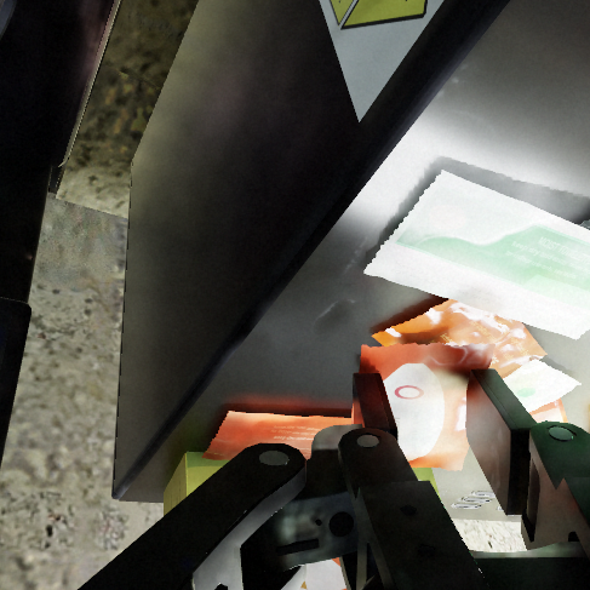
What's the range from the camera to point x=381, y=291 (inches)? A rough figure will do. Leave out the unit.

8

Quick one: depth of point x=471, y=223 (inches)? A rough figure will do. Leave out the unit.

7

Give me the range from the camera to point x=533, y=270. I need it in inches. A rough figure will do. Leave out the unit.

7

the depth at point x=142, y=207 (inches)? A rough figure will do. Leave out the unit.

15

Point x=474, y=251 further away than point x=230, y=30? True or false?

false

